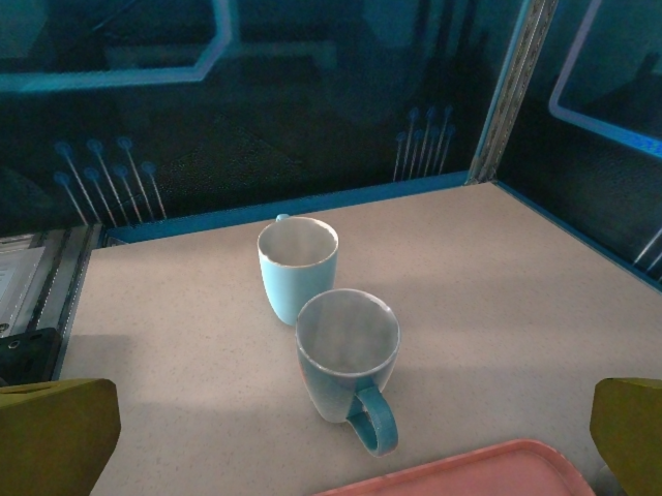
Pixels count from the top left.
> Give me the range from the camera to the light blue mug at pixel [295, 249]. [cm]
About 39.3 cm
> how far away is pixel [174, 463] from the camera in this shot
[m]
About 0.273 m
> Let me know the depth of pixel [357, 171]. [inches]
About 24.9 in
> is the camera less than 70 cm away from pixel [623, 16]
Yes
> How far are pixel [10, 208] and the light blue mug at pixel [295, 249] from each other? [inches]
About 16.3 in
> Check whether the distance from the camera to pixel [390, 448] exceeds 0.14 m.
Yes
